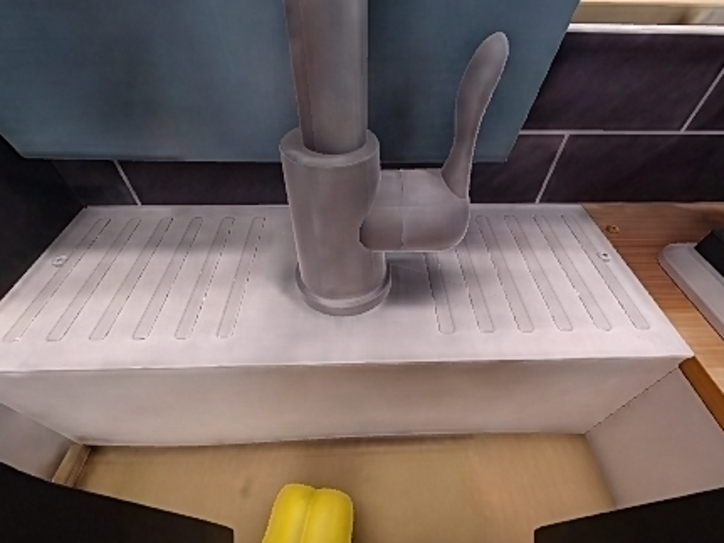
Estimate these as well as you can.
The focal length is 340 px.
- Pixel (531, 100) and the faucet at (328, 84): distance?
- 9.3 cm.
- Where along the depth axis is the tap lever at (434, 192), counting from the camera?
- 13.2 cm.
- From the camera, how far is the faucet at (328, 84)?
- 10.4 cm.
- Tell me if pixel (267, 495) is nearer to the camera than 10 cm. Yes or no?
- No.
- ok so pixel (264, 469) and pixel (531, 100), which one is further away from the camera in this shot
- Pixel (264, 469).
- distance pixel (24, 422) and the tap lever at (434, 192)
- 23.4 cm.
- Determine whether pixel (593, 437) is positioned at a distance of less than 40 cm from the camera. Yes or no?
- Yes.
- What's the camera's distance to pixel (249, 78)?
- 13.7 cm.
